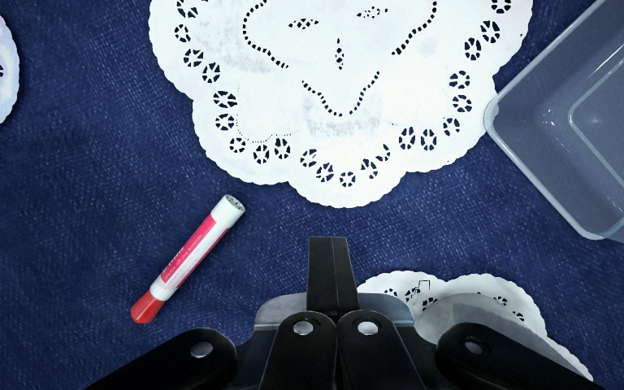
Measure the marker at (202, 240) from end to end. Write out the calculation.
Physical size ≈ 9.3 cm
Endpoints: (155, 298), (237, 199)
Apparent size = sqrt((237 - 155)^2 + (298 - 199)^2) = 129 px
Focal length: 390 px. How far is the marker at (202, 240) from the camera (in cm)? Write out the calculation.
Distance = focal length * physical size / apparent size = 390 * 9.3 / 129 = 28.1 cm
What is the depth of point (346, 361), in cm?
6.7
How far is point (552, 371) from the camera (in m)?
0.064
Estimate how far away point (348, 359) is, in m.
0.067
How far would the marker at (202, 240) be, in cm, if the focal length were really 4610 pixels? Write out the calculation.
Distance = focal length * physical size / apparent size = 4610 * 9.3 / 129 = 332.3 cm
